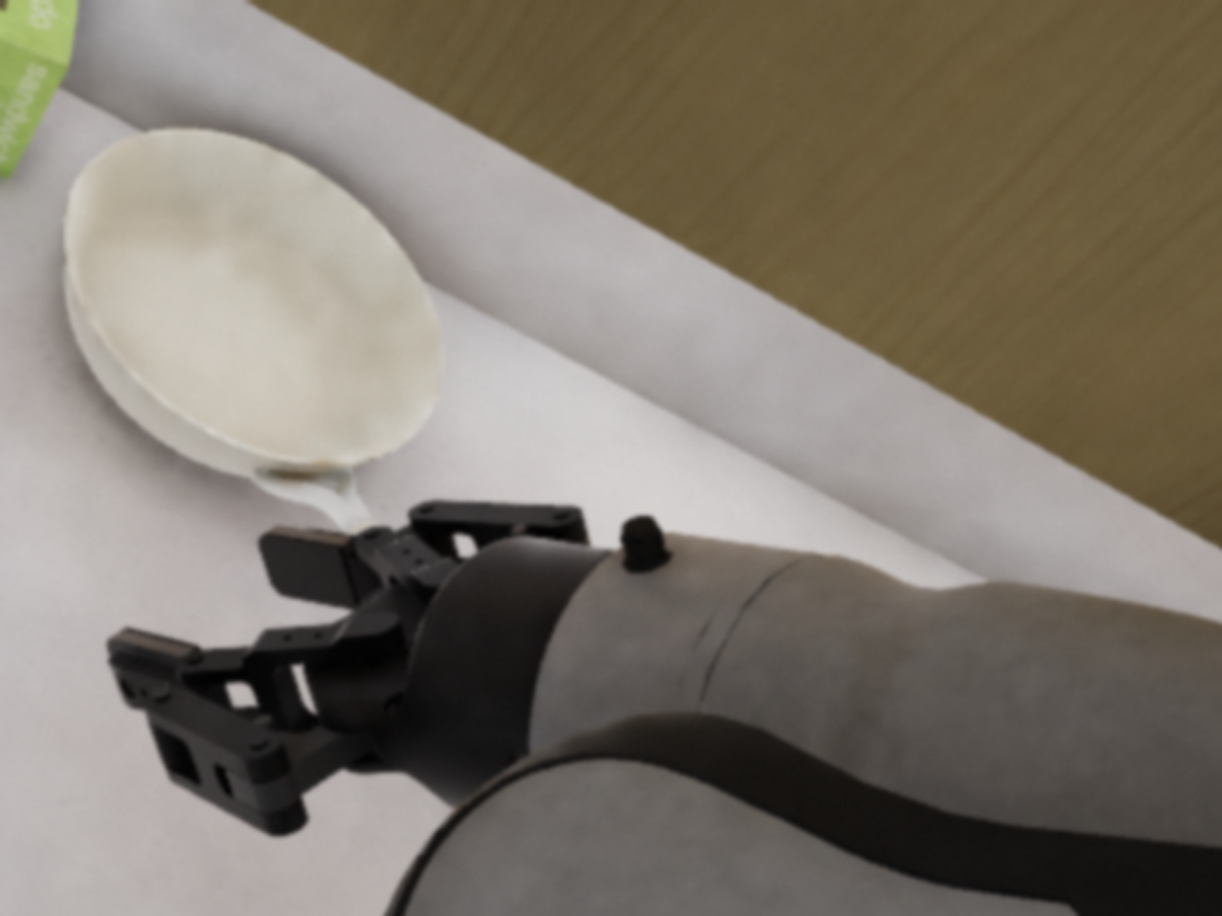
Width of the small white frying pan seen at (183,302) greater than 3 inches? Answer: yes
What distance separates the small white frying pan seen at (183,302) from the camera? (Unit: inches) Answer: 33.5 inches
